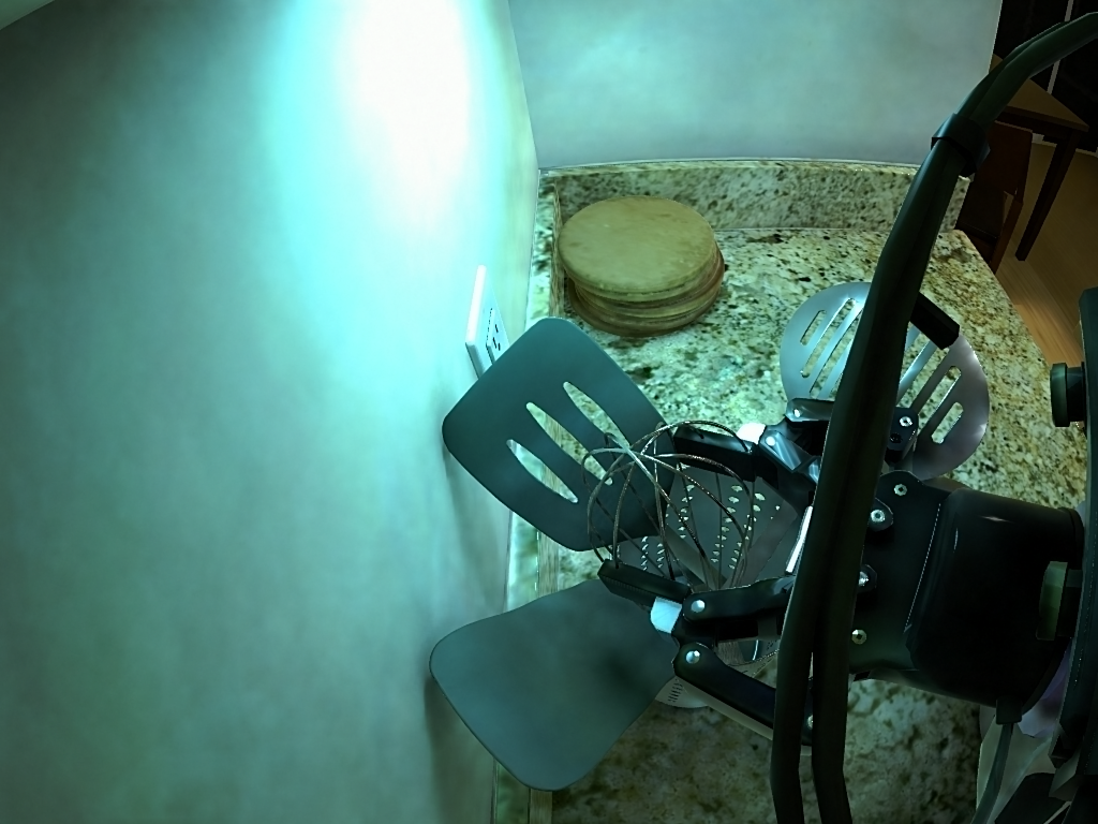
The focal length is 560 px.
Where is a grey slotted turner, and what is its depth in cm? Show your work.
Pixel: (510, 383)
Edge pixels: (501, 502), (621, 368)
Apparent span = √((621 − 501)² + (502 − 368)²) = 180 px
True span ≈ 8.5 cm
Distance from the camera = focal length × true span ÷ apparent span = 560 × 8.5 ÷ 180 = 26.4 cm
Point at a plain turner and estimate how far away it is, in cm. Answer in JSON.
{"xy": [554, 712], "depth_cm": 20.2}
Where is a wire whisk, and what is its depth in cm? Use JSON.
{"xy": [656, 435], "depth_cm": 20.7}
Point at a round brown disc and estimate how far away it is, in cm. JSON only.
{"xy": [635, 324], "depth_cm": 60.8}
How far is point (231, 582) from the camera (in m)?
0.104
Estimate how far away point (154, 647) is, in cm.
7.8
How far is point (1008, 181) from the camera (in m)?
1.052
